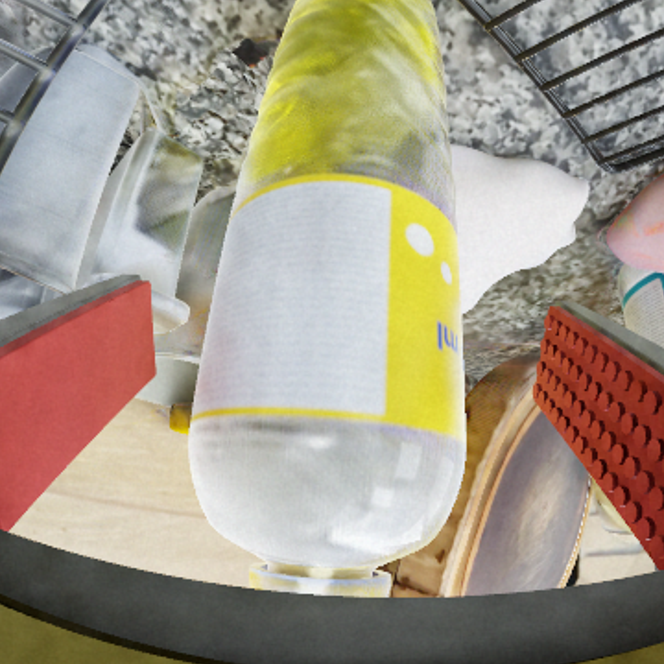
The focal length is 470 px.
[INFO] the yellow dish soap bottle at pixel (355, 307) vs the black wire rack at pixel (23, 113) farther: The black wire rack.
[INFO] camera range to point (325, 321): 8cm.
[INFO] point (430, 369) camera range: 8cm.
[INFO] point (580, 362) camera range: 7cm.
